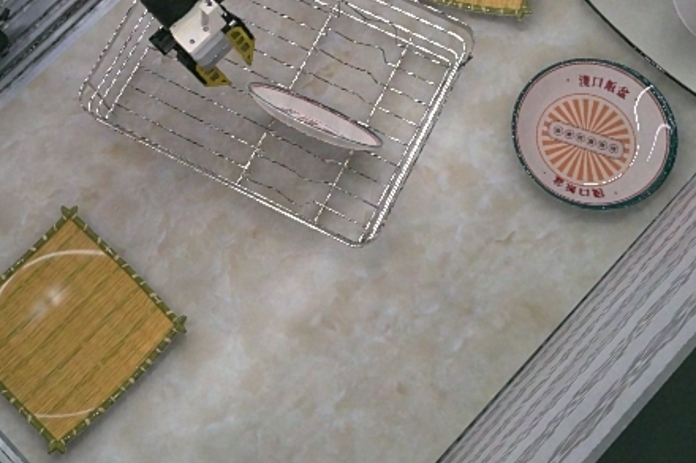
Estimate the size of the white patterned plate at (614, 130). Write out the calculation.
Actual size ≈ 20.2 cm
Edge pixels: (510, 134), (673, 134)
Size in pixels = 673 − 510 = 163 px
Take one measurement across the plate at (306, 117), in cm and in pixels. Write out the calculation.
Actual size ≈ 17.0 cm
Edge pixels: (247, 89), (379, 148)
Size in pixels = √((379 − 247)² + (148 − 89)²) = 145 px
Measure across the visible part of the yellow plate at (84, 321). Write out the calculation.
Actual size ≈ 21.1 cm
Edge pixels: (5, 271), (124, 392)
Size in pixels = √((124 − 5)² + (392 − 271)²) = 170 px
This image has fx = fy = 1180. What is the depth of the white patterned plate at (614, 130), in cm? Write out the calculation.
Distance = focal length × actual size ÷ size in pixels = 1180 × 20.2 ÷ 163 = 146.2 cm
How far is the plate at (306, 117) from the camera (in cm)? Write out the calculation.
Distance = focal length × actual size ÷ size in pixels = 1180 × 17.0 ÷ 145 = 138.3 cm
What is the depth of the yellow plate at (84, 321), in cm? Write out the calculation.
Distance = focal length × actual size ÷ size in pixels = 1180 × 21.1 ÷ 170 = 146.5 cm
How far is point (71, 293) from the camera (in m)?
1.447
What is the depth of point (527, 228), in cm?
146.0
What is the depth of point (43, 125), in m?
1.533
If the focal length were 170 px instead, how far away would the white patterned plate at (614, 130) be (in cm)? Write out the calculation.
Distance = focal length × actual size ÷ size in pixels = 170 × 20.2 ÷ 163 = 21.1 cm
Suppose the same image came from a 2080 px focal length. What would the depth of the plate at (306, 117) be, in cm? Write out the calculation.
Distance = focal length × actual size ÷ size in pixels = 2080 × 17.0 ÷ 145 = 243.9 cm
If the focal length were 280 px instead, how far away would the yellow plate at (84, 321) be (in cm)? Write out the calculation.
Distance = focal length × actual size ÷ size in pixels = 280 × 21.1 ÷ 170 = 34.8 cm
